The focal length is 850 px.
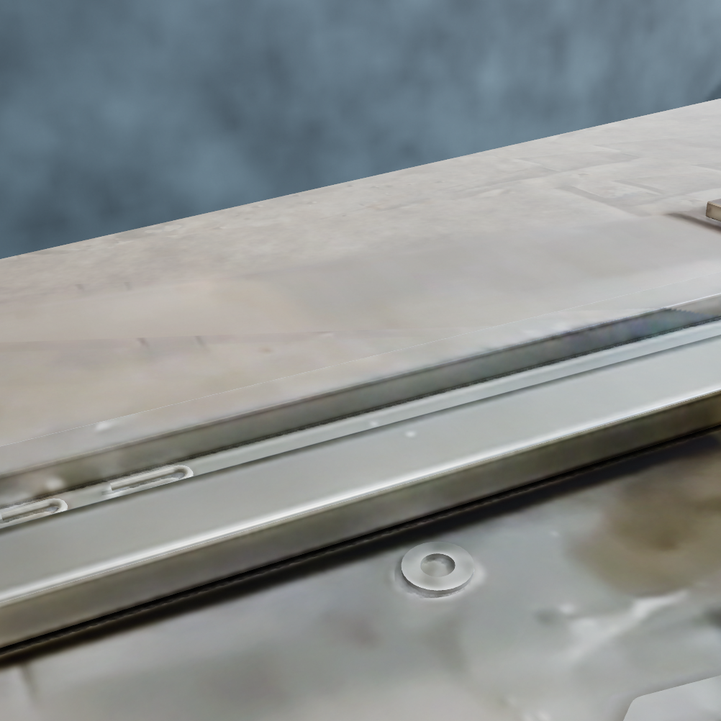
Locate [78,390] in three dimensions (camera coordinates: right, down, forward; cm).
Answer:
(-15.3, 1.6, 46.2)

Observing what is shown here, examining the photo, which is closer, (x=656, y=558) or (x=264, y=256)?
(x=656, y=558)

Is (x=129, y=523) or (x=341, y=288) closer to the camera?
(x=129, y=523)

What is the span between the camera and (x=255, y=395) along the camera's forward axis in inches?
16.15

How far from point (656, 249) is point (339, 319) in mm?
239

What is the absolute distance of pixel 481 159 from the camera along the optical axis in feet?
2.787

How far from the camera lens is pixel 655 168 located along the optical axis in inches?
30.82

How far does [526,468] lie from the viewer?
35.1 centimetres

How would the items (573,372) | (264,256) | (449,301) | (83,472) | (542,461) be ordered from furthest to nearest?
(264,256), (449,301), (573,372), (83,472), (542,461)

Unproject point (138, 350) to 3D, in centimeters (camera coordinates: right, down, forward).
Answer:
(-13.1, -0.6, 50.2)

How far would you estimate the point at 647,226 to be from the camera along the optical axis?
2.106ft

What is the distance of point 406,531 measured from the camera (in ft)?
1.107

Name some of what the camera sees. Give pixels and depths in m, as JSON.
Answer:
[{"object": "long metal bar", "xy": [566, 338], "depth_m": 0.453}, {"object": "loose washer", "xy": [416, 578], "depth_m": 0.309}, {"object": "long steel channel", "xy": [460, 450], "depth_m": 0.347}]

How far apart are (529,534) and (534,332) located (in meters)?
0.150

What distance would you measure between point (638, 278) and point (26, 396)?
379 millimetres

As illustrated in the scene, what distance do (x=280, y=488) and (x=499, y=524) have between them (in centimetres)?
8.8

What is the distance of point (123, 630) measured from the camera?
0.298m

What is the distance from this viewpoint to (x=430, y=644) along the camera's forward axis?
0.284 meters
